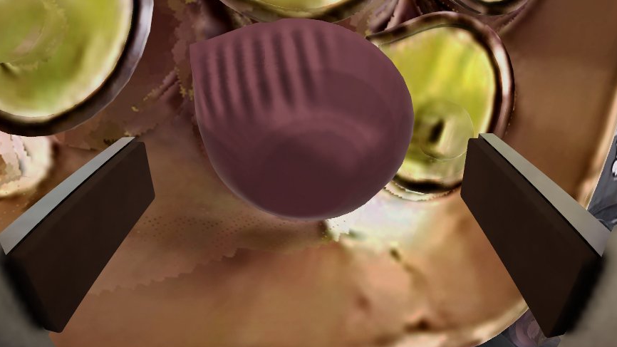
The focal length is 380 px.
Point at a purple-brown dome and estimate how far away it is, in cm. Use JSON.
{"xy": [310, 100], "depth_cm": 9.1}
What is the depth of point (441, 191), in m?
0.14
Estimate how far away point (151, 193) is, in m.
0.09
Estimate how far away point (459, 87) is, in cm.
13.4
